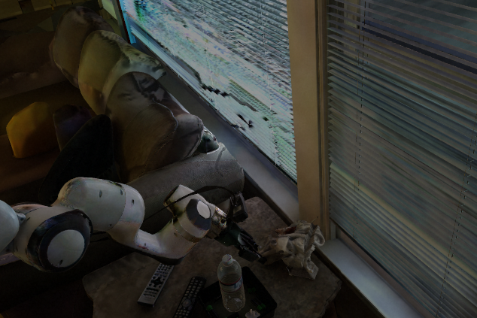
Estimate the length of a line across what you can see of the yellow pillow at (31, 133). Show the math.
True size ~ 23.2 cm
Endpoints: (25, 107), (36, 153)
Apparent size = sqrt((36 - 25)**2 + (153 - 107)**2) = 47 px
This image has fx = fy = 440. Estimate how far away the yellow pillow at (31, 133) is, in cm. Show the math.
Depth = focal length * true size / apparent size = 440 * 23.2 / 47 = 217.2 cm
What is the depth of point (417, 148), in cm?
94.1
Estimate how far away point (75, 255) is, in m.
0.806
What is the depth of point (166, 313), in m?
1.236
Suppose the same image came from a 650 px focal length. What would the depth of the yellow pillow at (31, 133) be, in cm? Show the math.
Depth = focal length * true size / apparent size = 650 * 23.2 / 47 = 320.9 cm
